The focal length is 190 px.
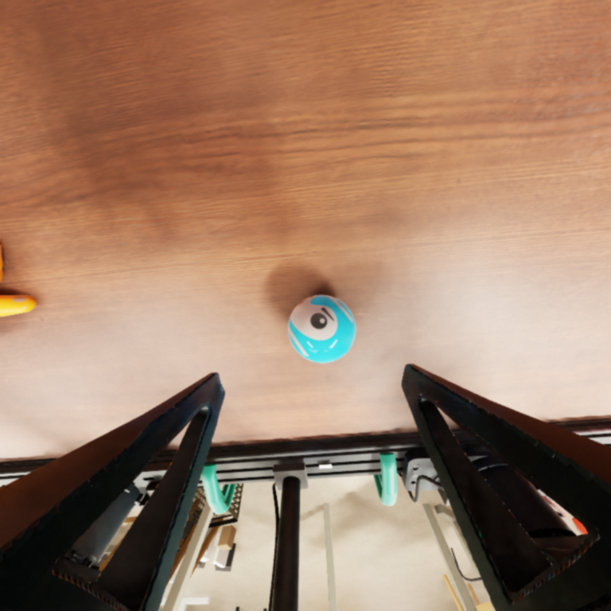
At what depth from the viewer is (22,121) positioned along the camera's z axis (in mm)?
141

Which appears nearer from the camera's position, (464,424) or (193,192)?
(464,424)

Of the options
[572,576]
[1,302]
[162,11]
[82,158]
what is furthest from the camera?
[1,302]

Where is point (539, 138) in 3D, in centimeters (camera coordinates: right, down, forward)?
(17.6, -12.5, 14.2)

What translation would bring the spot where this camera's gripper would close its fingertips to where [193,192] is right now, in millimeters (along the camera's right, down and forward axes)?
(-97, -131, 61)

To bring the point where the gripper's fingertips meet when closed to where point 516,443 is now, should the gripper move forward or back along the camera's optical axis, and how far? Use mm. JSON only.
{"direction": "back", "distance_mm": 51}

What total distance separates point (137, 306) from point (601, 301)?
1.528ft

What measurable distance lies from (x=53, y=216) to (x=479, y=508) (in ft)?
1.07

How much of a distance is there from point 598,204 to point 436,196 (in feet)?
0.44

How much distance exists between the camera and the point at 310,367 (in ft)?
0.72

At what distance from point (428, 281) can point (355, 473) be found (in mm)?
276

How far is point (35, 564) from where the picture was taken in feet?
0.10

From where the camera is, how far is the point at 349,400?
9.30 inches

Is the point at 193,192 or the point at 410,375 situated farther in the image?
the point at 193,192

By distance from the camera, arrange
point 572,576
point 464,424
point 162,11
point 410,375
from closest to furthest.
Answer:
point 572,576, point 464,424, point 410,375, point 162,11

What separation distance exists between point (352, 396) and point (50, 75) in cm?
37.5

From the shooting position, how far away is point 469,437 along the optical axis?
24.1cm

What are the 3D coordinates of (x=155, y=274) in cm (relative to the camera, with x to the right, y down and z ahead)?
(-14.4, -3.0, 18.2)

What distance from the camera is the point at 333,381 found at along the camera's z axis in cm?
22.6

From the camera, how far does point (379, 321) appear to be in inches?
7.75

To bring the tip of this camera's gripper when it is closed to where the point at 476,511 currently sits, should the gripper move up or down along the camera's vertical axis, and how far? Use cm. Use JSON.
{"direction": "down", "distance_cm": 2.9}

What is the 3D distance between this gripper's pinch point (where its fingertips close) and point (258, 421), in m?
0.20

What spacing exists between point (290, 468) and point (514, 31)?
435mm

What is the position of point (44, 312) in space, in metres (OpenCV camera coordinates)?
(-0.272, 0.007, 0.197)

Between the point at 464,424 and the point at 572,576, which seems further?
the point at 464,424

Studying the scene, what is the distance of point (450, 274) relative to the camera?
0.587 feet

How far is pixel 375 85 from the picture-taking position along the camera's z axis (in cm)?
13.2
